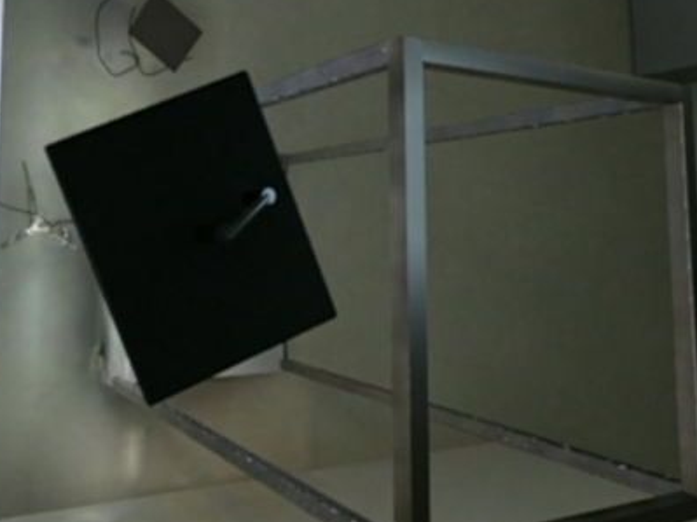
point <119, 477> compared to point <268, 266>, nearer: Point <268, 266>
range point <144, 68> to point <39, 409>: 4 feet
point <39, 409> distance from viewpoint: 7 feet
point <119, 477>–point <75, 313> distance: 2 feet
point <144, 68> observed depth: 8 feet
